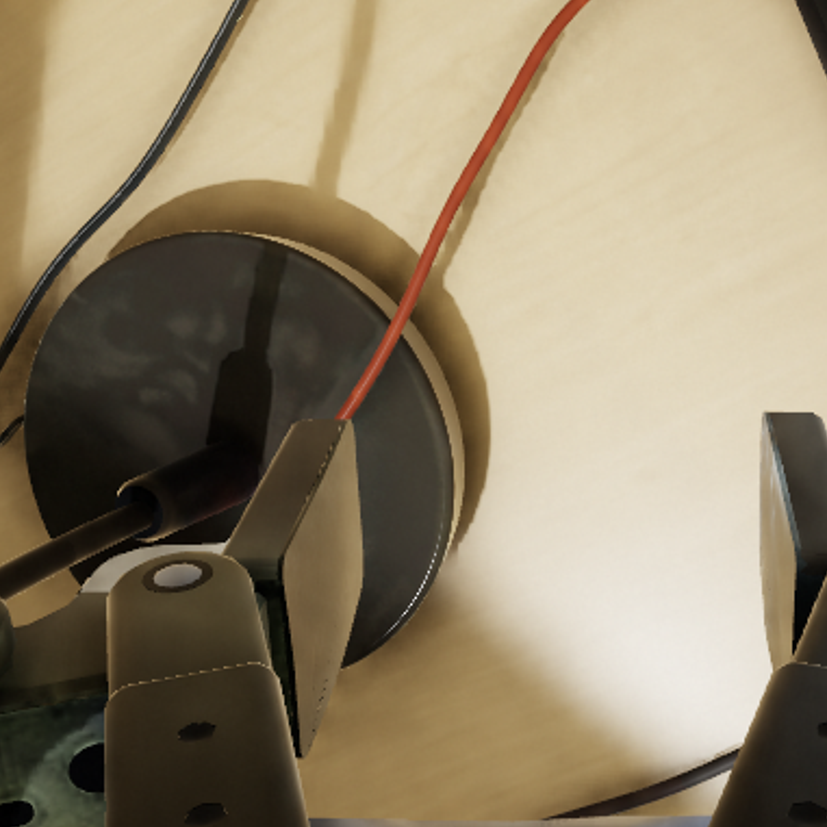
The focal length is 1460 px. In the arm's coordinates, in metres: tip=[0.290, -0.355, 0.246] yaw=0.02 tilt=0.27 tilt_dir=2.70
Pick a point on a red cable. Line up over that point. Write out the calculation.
Red cable: at (478, 157)
Where the gripper would land: (783, 247)
Offset right in the picture: about -0.070 m
Offset up in the picture: about 0.021 m
Picture right, in the arm's axes = (cos(yaw), sin(yaw)) = (cos(0.02), sin(0.02)) = (1.000, 0.020)
Picture up, in the arm's axes = (-sin(yaw), cos(yaw)) = (-0.020, 1.000)
Move = offset right * picture right + offset up * picture up = -0.070 * (1.000, 0.020) + 0.021 * (-0.020, 1.000) = (-0.070, 0.020) m
Goal = tip + move = (0.290, -0.355) + (-0.070, 0.020) = (0.220, -0.335) m
Length of the move = sqrt((-0.070)^2 + 0.020^2) = 0.073 m
Lined up before moving (within 0.02 m)? 0.073 >= 0.02, so no
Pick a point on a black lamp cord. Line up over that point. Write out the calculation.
Black lamp cord: at (33, 304)
Where the gripper would land: (783, 247)
Offset right in the picture: about -0.201 m
Offset up in the picture: about -0.021 m
Picture right, in the arm's axes = (cos(yaw), sin(yaw)) = (cos(0.02), sin(0.02)) = (1.000, 0.020)
Picture up, in the arm's axes = (-sin(yaw), cos(yaw)) = (-0.020, 1.000)
Move = offset right * picture right + offset up * picture up = -0.201 * (1.000, 0.020) + (-0.021) * (-0.020, 1.000) = (-0.201, -0.025) m
Goal = tip + move = (0.290, -0.355) + (-0.201, -0.025) = (0.089, -0.380) m
Length of the move = sqrt((-0.201)^2 + (-0.025)^2) = 0.203 m
Lined up before moving (within 0.02 m)? 0.203 >= 0.02, so no
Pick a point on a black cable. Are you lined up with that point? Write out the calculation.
Black cable: at (671, 786)
Where the gripper would land: (783, 247)
Offset right in the picture: about -0.026 m
Offset up in the picture: about -0.144 m
Picture right, in the arm's axes = (cos(yaw), sin(yaw)) = (cos(0.02), sin(0.02)) = (1.000, 0.020)
Picture up, in the arm's axes = (-sin(yaw), cos(yaw)) = (-0.020, 1.000)
Move = offset right * picture right + offset up * picture up = -0.026 * (1.000, 0.020) + (-0.144) * (-0.020, 1.000) = (-0.023, -0.145) m
Goal = tip + move = (0.290, -0.355) + (-0.023, -0.145) = (0.267, -0.500) m
Length of the move = sqrt((-0.023)^2 + (-0.145)^2) = 0.147 m
Lined up (within 0.02 m)? 0.147 >= 0.02, so no
